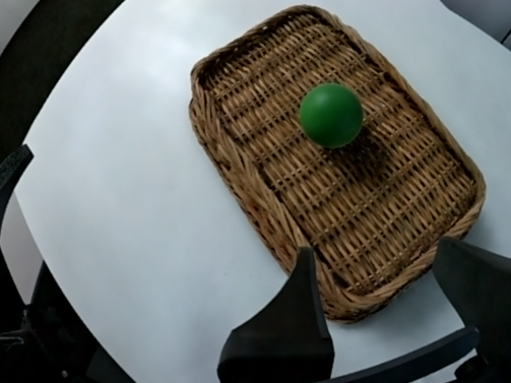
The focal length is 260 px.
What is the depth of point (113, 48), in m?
0.334
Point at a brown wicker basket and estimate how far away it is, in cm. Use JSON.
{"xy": [289, 150], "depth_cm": 20.1}
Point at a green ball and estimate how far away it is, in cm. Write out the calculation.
Position in the image: (327, 118)
Edge pixels: (331, 83), (331, 148)
Apparent span = 148 - 83 = 65 px
True span ≈ 4.2 cm
Depth = focal length * true span / apparent span = 260 * 4.2 / 65 = 16.8 cm
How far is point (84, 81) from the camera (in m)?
0.327
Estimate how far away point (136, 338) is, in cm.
23.2
